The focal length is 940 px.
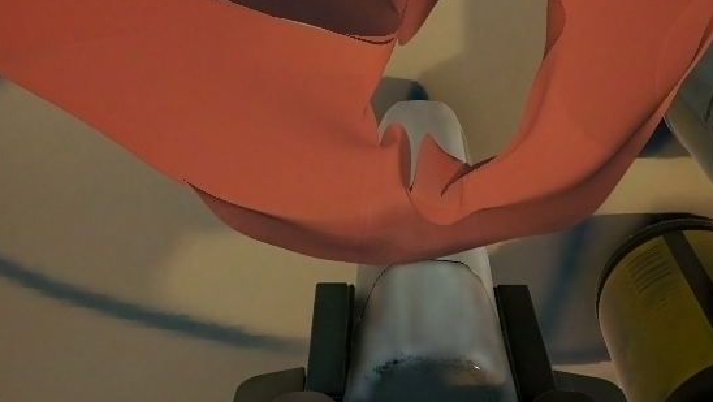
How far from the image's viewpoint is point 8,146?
27.3cm

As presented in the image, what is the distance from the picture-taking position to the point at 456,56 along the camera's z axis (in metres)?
0.26

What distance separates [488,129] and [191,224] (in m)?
0.09

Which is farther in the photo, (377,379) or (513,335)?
(513,335)

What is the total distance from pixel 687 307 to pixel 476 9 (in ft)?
0.31

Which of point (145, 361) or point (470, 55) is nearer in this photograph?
point (470, 55)

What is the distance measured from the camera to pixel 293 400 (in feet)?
0.47

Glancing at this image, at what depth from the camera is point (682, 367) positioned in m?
0.21

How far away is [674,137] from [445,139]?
0.08m

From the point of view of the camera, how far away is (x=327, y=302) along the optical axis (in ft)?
0.57

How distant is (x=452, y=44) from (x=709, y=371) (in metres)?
0.11

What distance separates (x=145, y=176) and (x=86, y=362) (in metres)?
0.07

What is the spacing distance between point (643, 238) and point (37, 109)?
0.576 ft

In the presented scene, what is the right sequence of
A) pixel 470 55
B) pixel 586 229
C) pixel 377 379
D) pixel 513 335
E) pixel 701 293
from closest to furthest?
pixel 377 379 < pixel 513 335 < pixel 701 293 < pixel 470 55 < pixel 586 229

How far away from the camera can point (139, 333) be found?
0.30 m

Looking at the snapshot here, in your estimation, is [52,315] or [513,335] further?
[52,315]

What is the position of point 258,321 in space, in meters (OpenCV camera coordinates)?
(-0.030, 0.038, 0.294)

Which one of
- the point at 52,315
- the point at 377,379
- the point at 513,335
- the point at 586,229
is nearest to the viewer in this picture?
the point at 377,379

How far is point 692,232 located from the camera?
0.854ft

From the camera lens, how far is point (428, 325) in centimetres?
14.3

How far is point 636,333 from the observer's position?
9.40 inches

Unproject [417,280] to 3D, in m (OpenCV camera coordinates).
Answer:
(0.010, 0.013, 0.155)

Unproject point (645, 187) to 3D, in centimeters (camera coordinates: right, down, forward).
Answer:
(8.3, -0.4, 26.9)
